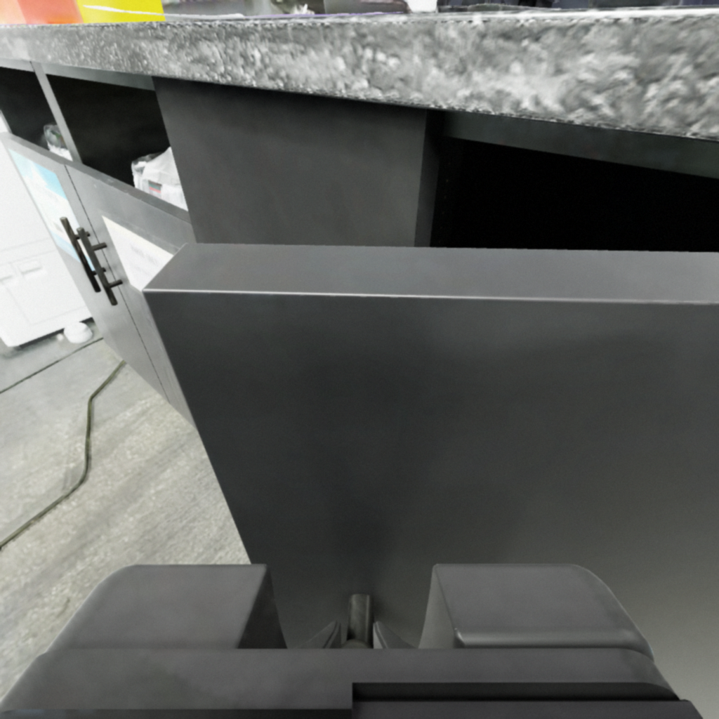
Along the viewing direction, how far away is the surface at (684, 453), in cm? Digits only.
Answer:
8.7
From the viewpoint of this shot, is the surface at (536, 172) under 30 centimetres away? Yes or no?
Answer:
No.
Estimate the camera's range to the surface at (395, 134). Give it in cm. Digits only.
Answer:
23.3
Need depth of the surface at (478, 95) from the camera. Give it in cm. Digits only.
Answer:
18.2
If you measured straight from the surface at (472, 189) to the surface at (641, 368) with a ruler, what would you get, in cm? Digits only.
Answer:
84.6
